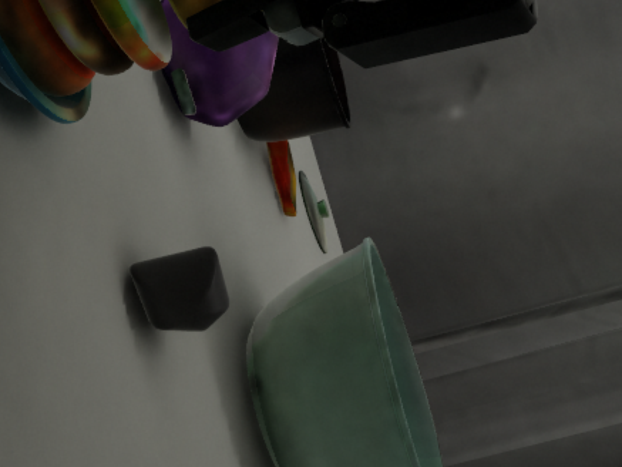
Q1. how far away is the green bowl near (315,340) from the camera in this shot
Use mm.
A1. ~468 millimeters

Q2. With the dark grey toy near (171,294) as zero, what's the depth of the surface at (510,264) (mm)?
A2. ~917 millimeters

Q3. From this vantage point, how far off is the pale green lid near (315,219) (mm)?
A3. ~944 millimeters

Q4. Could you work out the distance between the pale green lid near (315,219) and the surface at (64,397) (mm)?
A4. ~678 millimeters

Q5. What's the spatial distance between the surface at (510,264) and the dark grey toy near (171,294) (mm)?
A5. ~972 millimeters

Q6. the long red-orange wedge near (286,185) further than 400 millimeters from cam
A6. yep

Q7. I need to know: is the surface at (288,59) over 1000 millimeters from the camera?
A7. nope

